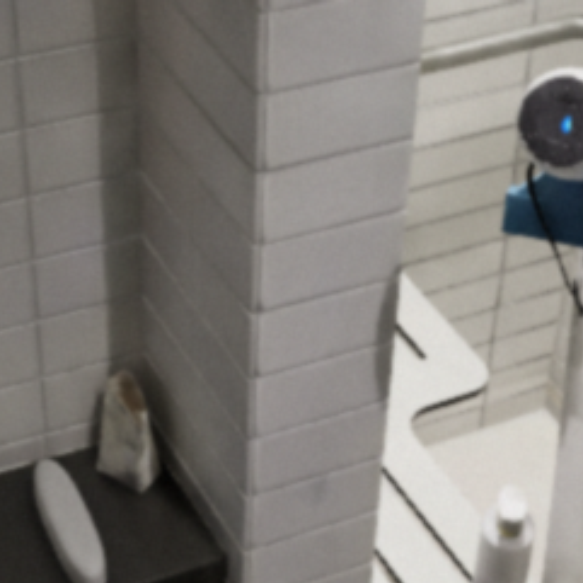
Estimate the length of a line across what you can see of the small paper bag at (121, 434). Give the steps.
Actual size ~ 11.7 cm
Endpoints: (108, 380), (134, 488)
Apparent size = sqrt((134 - 108)**2 + (488 - 380)**2) = 111 px
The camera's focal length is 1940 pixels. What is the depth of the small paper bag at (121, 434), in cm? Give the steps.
Depth = focal length * actual size / apparent size = 1940 * 11.7 / 111 = 204.5 cm
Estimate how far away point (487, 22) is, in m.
2.913
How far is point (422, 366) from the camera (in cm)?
288.2
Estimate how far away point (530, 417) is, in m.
3.567
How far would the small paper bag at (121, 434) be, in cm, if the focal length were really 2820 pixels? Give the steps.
Depth = focal length * actual size / apparent size = 2820 * 11.7 / 111 = 297.2 cm
